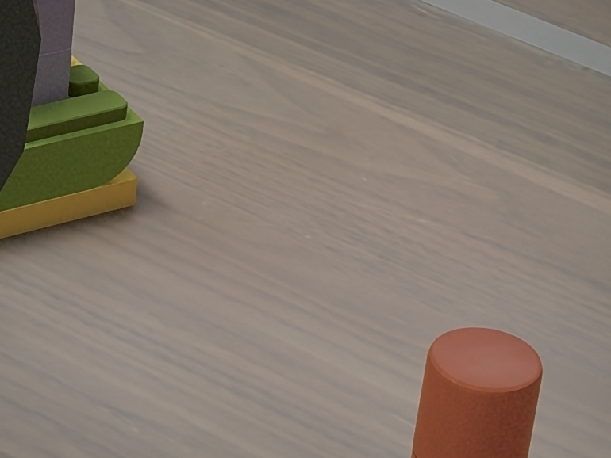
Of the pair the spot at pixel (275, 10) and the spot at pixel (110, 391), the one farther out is the spot at pixel (275, 10).
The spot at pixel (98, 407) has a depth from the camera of 0.844 m.
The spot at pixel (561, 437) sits 0.855 m from the camera.
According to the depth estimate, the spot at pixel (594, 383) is 0.879 m from the camera.
